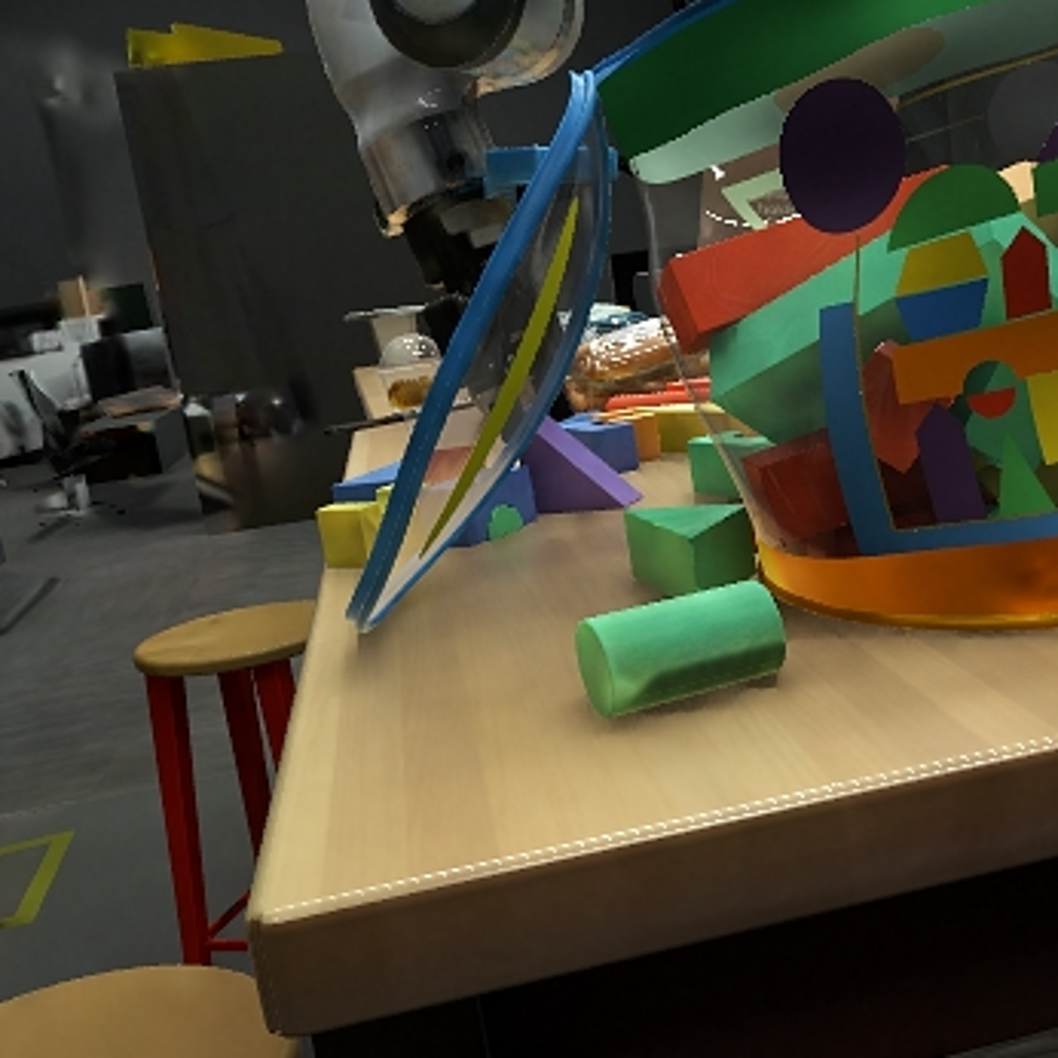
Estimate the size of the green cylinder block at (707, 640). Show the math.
Physical span ≈ 7.9 cm
Edges: (581, 672), (782, 622)
Span in pixels = √((782 − 581)² + (672 − 622)²) = 207 px
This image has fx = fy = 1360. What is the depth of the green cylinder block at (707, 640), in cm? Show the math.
Distance = focal length × physical span / span in pixels = 1360 × 7.9 / 207 = 51.9 cm
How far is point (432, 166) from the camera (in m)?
0.898
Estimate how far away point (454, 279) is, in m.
0.916
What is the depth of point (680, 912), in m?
0.410
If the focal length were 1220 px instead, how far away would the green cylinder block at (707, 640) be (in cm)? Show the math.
Distance = focal length × physical span / span in pixels = 1220 × 7.9 / 207 = 46.6 cm
